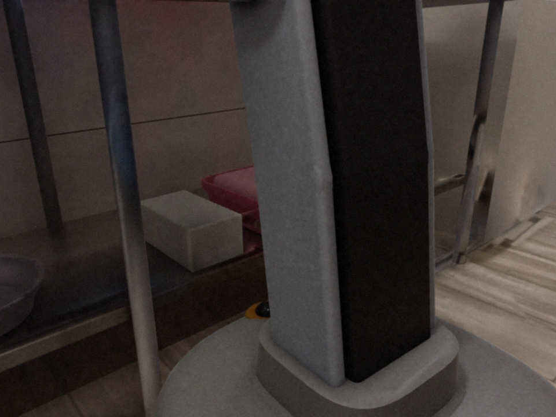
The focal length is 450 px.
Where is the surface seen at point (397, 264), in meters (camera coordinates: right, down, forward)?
(0.144, 0.069, 0.561)

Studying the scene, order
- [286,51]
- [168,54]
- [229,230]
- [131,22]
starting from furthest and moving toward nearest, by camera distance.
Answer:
[168,54] > [131,22] > [229,230] > [286,51]

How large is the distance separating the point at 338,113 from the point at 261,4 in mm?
143

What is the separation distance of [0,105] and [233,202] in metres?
0.589

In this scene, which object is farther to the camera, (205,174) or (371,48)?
(205,174)

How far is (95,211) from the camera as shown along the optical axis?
1232 millimetres

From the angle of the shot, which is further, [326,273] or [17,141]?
[17,141]

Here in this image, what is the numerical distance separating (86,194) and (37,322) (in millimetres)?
547

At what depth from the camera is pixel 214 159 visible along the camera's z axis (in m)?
1.461

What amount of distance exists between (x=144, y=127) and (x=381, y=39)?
912 millimetres

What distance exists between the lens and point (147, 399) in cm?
81.8

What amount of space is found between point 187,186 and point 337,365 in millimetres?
987

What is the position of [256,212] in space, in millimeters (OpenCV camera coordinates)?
(-45, 9, 952)

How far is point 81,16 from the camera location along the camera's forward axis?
42.68 inches

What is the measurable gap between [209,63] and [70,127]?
461 mm

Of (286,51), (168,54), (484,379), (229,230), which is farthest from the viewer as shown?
(168,54)

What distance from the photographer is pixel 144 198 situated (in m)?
1.326

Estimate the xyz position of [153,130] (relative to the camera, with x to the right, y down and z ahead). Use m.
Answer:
(-0.362, -0.228, 1.289)

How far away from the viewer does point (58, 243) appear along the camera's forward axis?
101.4cm

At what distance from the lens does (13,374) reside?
1.036 metres

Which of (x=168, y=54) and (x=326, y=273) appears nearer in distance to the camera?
(x=326, y=273)

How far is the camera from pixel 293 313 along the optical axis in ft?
1.851

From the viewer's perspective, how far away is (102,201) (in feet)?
4.067
